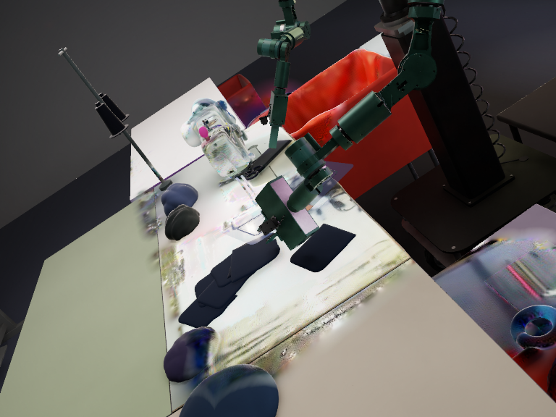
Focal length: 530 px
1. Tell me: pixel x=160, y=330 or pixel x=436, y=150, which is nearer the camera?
pixel x=160, y=330
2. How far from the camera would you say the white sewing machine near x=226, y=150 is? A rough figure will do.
150cm
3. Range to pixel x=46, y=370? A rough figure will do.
148cm
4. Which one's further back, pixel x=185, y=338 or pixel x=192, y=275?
pixel x=192, y=275
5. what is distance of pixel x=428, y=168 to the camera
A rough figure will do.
271cm
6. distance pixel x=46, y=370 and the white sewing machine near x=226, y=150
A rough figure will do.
80cm
